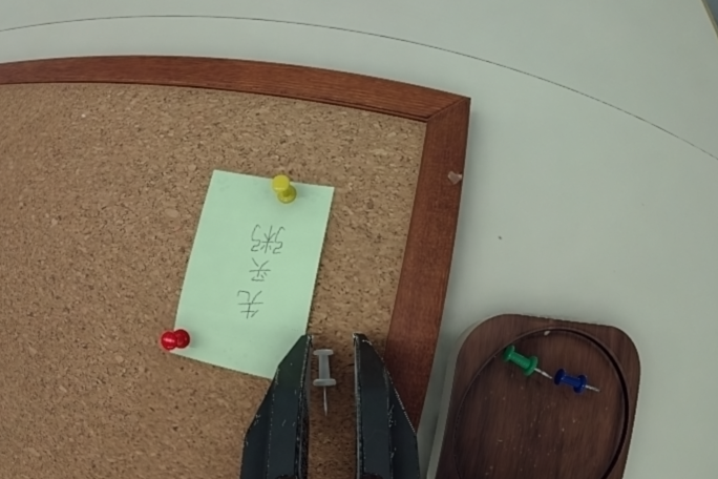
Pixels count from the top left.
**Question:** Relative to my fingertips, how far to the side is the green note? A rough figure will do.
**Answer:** Left 0.03 m

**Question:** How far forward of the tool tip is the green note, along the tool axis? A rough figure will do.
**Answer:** About 0.03 m

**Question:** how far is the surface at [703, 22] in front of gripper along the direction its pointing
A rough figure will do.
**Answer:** About 0.21 m

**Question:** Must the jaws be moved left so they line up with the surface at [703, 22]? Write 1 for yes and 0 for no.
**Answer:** 0

